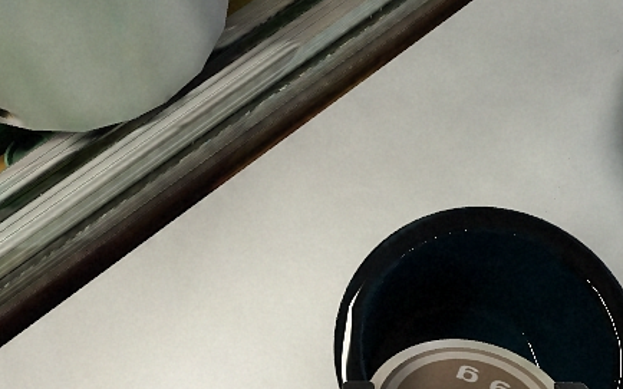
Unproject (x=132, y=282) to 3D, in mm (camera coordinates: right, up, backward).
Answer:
(-87, -43, -356)

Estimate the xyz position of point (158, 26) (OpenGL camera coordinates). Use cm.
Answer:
(-6.4, 7.0, -31.7)

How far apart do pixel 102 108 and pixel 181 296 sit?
0.095 meters

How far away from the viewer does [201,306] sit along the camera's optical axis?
349 mm

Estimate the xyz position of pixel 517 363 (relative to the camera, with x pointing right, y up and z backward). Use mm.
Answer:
(47, -39, -163)

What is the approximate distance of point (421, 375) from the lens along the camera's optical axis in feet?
0.530

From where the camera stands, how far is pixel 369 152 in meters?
0.380

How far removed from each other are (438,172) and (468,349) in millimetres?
213

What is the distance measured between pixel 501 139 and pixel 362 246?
9.3cm

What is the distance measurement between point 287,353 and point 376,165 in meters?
0.107

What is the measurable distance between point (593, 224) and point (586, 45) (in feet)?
0.344

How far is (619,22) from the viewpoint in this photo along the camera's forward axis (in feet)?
1.332

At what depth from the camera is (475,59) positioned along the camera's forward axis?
0.400 metres

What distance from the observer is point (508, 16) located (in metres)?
0.411

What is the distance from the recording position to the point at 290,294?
34.9cm

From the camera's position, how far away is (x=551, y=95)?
389 mm

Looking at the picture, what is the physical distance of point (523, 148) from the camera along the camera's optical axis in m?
0.376
